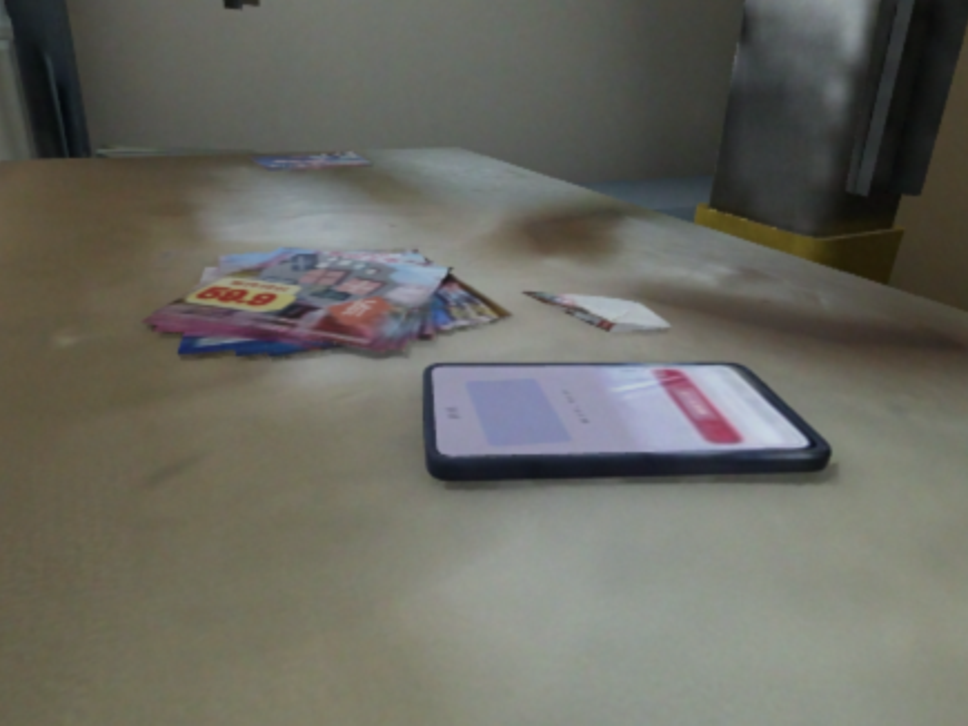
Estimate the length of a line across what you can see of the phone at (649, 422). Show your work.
Physical size ≈ 16.2 cm
Endpoints: (422, 422), (807, 422)
Apparent size = 807 − 422 = 385 px
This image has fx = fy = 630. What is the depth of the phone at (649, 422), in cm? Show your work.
Distance = focal length × physical size ÷ apparent size = 630 × 16.2 ÷ 385 = 26.5 cm
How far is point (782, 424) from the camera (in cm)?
26.3
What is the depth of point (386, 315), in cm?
35.8
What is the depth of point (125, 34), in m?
1.665
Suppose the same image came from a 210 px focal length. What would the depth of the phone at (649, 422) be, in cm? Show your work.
Distance = focal length × physical size ÷ apparent size = 210 × 16.2 ÷ 385 = 8.8 cm
